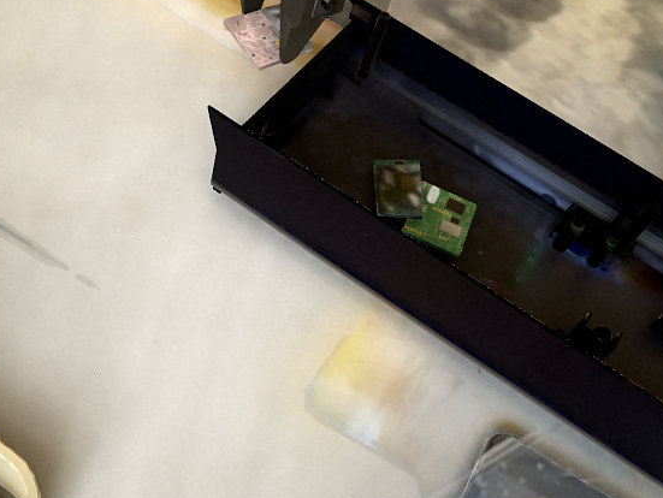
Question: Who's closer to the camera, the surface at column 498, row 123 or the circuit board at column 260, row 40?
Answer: the circuit board at column 260, row 40

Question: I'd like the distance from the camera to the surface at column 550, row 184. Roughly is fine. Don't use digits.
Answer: forty-three centimetres

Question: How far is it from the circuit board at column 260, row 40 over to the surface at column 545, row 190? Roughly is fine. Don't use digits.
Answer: eighteen centimetres

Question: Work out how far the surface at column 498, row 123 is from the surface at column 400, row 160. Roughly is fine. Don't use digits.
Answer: six centimetres

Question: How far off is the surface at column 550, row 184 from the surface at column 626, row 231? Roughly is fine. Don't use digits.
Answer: five centimetres

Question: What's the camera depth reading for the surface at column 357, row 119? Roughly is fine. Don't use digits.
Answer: forty-three centimetres

